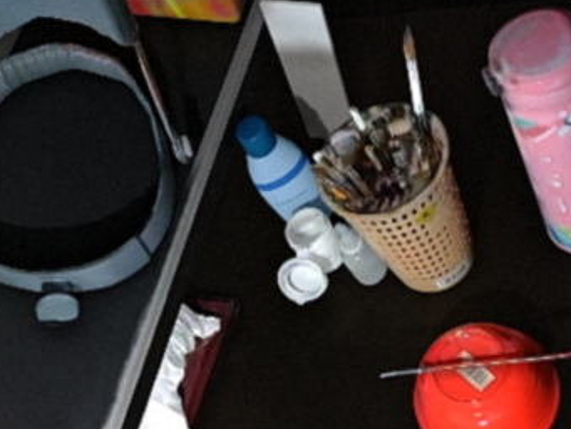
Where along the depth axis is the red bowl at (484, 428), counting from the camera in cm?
67.9
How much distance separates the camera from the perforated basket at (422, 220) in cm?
70.1
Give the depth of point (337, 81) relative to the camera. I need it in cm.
85.6
